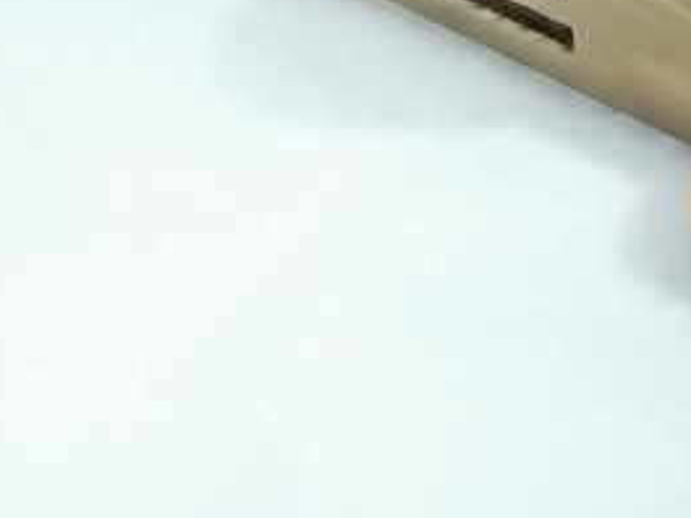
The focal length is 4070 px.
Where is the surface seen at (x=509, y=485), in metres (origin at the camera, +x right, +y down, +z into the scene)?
(0.043, 0.060, 1.068)

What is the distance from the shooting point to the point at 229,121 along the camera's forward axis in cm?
125.2

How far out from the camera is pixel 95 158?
48.95 inches

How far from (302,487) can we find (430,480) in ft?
0.113

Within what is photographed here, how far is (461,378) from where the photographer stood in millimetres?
1115

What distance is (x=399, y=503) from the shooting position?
1.068 metres

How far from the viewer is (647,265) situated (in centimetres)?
115.1

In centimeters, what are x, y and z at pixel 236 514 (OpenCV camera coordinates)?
(-2.9, 6.7, 107.3)

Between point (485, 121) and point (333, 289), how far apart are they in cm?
9.8

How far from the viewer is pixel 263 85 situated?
126.9cm

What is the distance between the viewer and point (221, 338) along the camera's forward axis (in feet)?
3.764

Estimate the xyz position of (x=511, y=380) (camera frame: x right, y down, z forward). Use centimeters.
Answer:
(4.5, 3.3, 111.0)

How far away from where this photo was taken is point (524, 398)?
1.102 meters

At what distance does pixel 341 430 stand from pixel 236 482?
0.112 ft

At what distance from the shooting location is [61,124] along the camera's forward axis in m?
1.264
